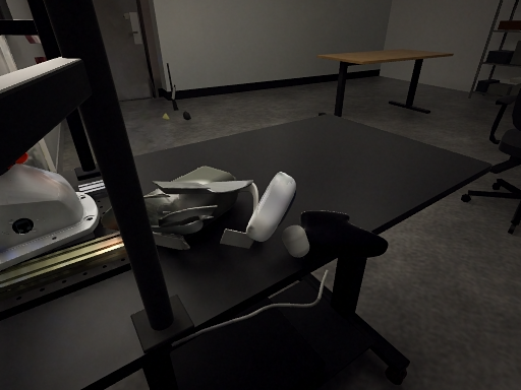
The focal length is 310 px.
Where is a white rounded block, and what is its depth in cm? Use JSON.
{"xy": [268, 208], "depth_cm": 39.9}
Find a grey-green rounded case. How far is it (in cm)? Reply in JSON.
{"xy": [169, 214], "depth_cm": 39.7}
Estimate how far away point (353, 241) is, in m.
0.440
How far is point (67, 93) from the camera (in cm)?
16.9
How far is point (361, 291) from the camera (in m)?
1.440
